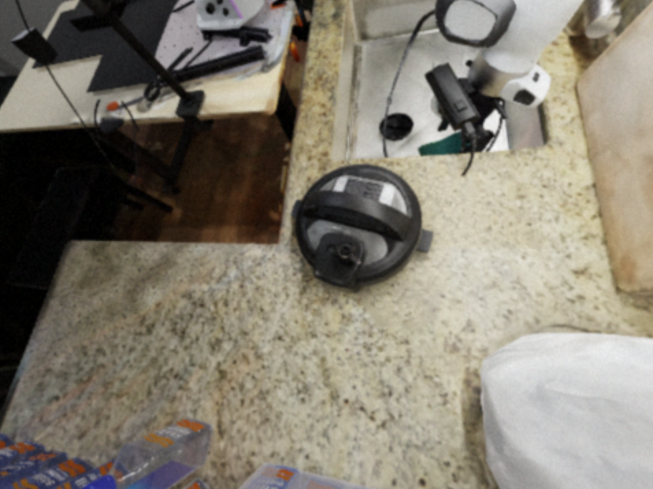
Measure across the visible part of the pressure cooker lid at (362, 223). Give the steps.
Physical size ≈ 21.6 cm
Edges: (302, 254), (417, 196)
Size in the image = √((417 − 302)² + (254 − 196)²) = 129 px
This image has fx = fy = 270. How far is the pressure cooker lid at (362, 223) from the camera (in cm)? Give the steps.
Distance = focal length × physical size ÷ size in the image = 270 × 21.6 ÷ 129 = 45.2 cm
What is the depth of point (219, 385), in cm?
47.5
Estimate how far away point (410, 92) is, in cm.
75.5
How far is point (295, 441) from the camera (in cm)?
41.9
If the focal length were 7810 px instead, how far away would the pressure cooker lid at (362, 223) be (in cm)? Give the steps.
Distance = focal length × physical size ÷ size in the image = 7810 × 21.6 ÷ 129 = 1307.7 cm
